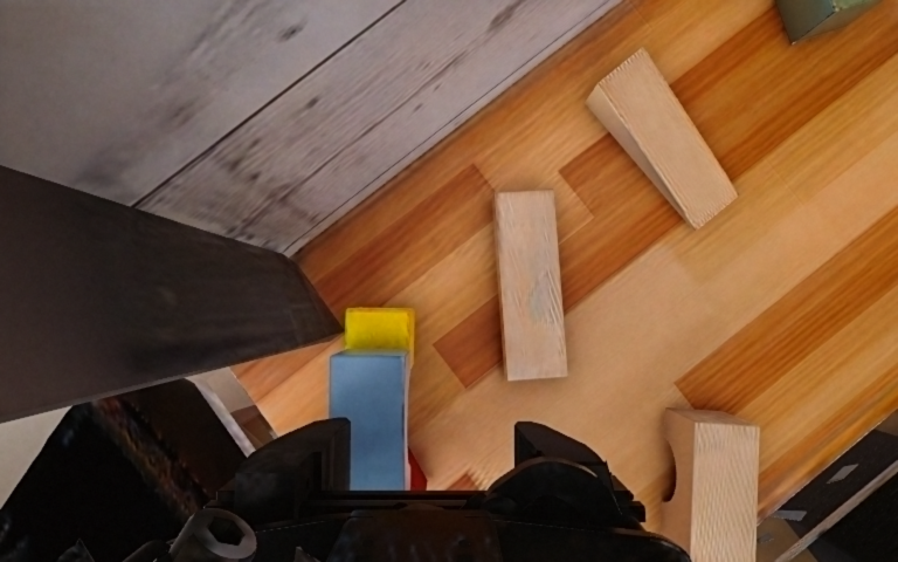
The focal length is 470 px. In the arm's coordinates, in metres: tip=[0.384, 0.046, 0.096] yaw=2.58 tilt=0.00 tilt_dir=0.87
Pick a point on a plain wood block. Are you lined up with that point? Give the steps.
Plain wood block: at (519, 246)
Where the gripper would land: (437, 403)
Gap right in the picture ≈ 0.039 m
Gap up in the picture ≈ 0.077 m
Picture right, in the arm's axes = (cos(yaw), sin(yaw)) = (cos(2.58), sin(2.58)) = (-0.846, 0.533)
Picture up, in the arm's axes = (-sin(yaw), cos(yaw)) = (-0.533, -0.846)
Move = gap right · picture right + gap up · picture up = 0.039 · (-0.846, 0.533) + 0.077 · (-0.533, -0.846) = (-0.074, -0.044) m
Target = tip + move = (0.384, 0.046) + (-0.074, -0.044) = (0.310, 0.002) m
Distance to move = √((-0.074)² + (-0.044)²) = 0.086 m
Lined up (within 0.02 m)? 0.086 ≥ 0.02, so no
